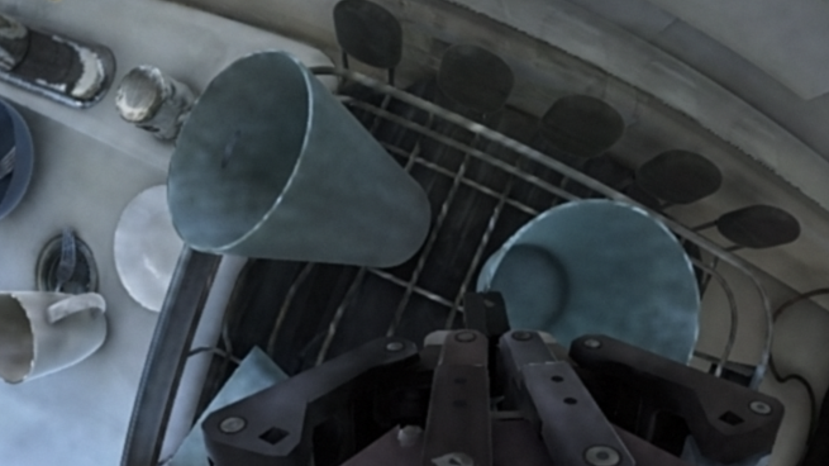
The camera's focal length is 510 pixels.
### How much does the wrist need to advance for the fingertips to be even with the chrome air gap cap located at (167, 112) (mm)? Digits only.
150

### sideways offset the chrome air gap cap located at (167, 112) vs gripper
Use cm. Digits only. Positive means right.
-20.1

